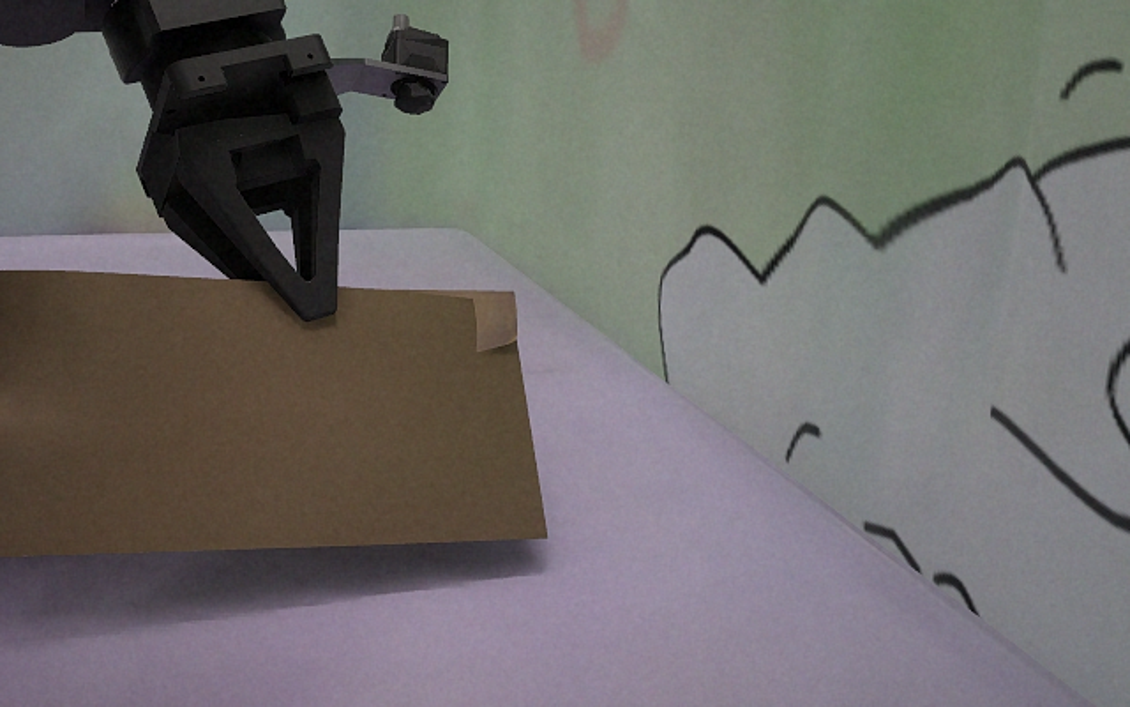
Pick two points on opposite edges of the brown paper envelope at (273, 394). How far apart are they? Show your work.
Physical size ~ 10.4 cm
Edge pixels: (273, 288), (273, 547)
Size in the image = 547 - 288 = 259 px
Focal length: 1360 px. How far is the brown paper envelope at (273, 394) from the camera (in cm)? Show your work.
Distance from the camera = focal length * physical size / size in the image = 1360 * 10.4 / 259 = 54.6 cm
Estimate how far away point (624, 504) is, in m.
0.631
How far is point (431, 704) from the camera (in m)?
0.470
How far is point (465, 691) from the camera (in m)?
0.479
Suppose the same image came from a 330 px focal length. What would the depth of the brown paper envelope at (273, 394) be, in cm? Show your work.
Distance from the camera = focal length * physical size / size in the image = 330 * 10.4 / 259 = 13.3 cm
